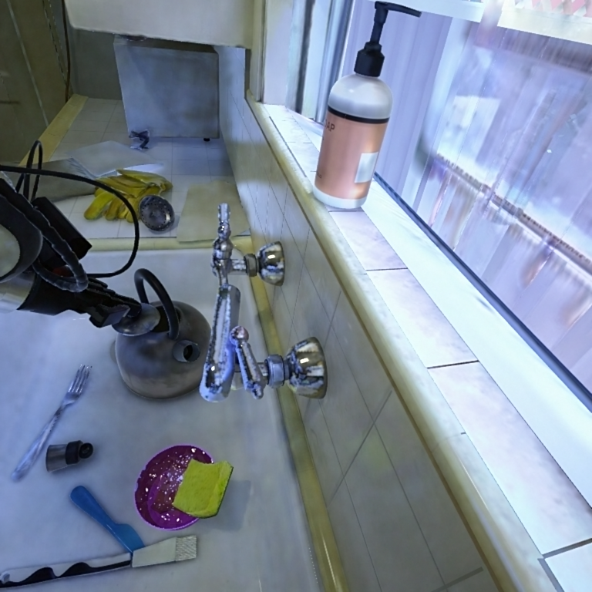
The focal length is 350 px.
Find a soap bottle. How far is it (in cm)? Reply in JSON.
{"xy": [360, 132], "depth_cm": 34.8}
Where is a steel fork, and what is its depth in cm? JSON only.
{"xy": [26, 459], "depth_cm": 57.5}
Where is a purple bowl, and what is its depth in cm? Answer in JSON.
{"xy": [151, 490], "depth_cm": 52.4}
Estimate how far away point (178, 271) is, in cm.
81.5
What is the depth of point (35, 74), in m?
1.346
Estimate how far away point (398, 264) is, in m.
0.334
